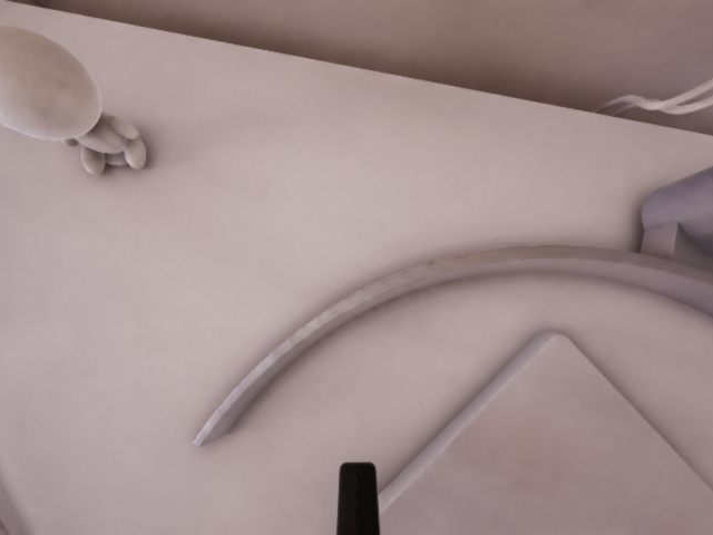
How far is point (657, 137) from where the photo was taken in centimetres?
15.9

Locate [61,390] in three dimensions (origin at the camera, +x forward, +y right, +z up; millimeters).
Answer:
(133, -153, -64)

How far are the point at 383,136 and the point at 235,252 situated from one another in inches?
4.39

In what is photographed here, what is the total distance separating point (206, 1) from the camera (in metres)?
0.176

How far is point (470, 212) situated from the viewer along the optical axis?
0.493 ft

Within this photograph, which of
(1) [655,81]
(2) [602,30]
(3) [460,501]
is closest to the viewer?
(3) [460,501]

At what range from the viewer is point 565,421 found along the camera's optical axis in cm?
12.3

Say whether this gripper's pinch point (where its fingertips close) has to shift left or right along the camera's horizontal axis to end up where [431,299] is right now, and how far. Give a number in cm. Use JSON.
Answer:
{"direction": "right", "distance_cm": 4.1}

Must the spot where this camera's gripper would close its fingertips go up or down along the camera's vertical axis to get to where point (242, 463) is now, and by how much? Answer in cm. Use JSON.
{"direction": "down", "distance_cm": 2.5}

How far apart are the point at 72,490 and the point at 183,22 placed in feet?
0.989

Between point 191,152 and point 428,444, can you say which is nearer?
point 428,444

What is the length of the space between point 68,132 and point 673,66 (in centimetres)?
32.9

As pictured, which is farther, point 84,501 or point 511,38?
point 511,38

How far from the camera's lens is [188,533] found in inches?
4.85

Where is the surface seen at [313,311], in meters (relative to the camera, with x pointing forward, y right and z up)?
(0.140, -0.023, -0.024)

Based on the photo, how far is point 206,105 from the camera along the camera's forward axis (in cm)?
16.0

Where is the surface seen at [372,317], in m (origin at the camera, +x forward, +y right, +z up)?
(0.140, 0.009, -0.027)

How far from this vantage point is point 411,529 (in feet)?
0.377

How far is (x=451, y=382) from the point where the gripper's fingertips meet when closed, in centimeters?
7.1

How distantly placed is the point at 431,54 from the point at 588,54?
3.72 inches

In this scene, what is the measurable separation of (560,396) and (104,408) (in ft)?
0.750

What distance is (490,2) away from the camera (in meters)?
0.145

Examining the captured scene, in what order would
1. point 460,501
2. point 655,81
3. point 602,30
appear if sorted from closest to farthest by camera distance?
point 460,501 → point 602,30 → point 655,81

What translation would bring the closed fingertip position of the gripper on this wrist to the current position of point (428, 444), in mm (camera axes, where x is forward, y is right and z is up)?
(44, 36, -16)

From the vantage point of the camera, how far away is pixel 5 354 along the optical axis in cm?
13.6

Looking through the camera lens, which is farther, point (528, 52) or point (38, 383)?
point (528, 52)

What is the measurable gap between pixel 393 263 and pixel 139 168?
0.160 m
